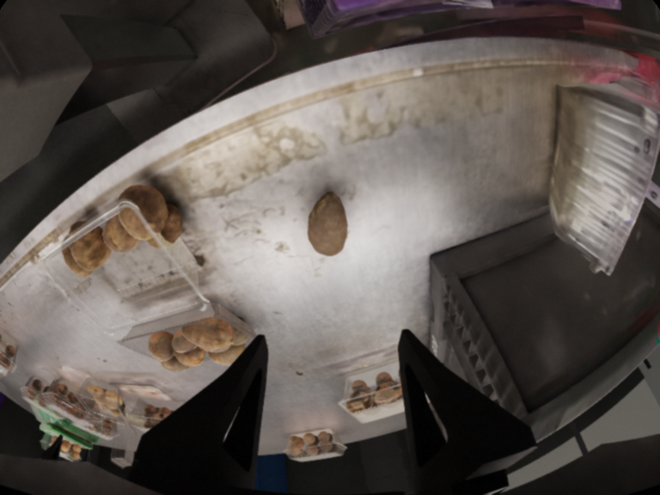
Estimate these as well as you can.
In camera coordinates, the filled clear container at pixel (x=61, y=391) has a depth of 38.7 centimeters.
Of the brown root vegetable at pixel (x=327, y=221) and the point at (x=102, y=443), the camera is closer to the brown root vegetable at pixel (x=327, y=221).
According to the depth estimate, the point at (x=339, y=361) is 42.5 centimeters from the camera.
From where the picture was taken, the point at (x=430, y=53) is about 17.5 centimeters away.
